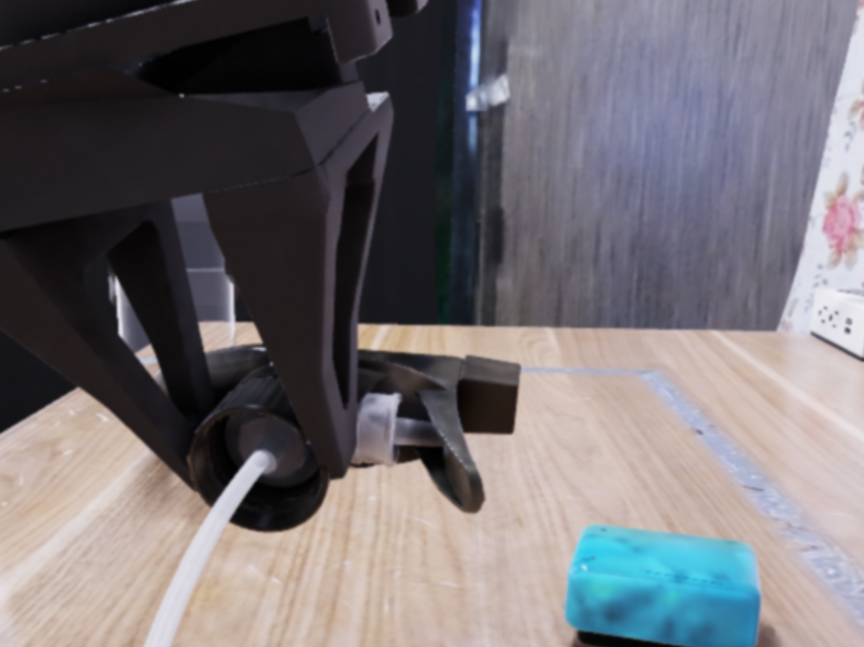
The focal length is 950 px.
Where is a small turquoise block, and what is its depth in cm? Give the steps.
Position in the image: (623, 579)
Edge pixels: (566, 582), (760, 607)
Span in pixels = √((760 - 566)² + (607 - 582)²) = 196 px
Real span ≈ 6.6 cm
Depth = focal length · real span / span in pixels = 950 · 6.6 / 196 = 32.0 cm
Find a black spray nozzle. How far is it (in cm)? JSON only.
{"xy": [277, 459], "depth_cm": 21.5}
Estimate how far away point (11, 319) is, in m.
0.180
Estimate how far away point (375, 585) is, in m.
0.407
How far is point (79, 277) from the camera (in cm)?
18.4
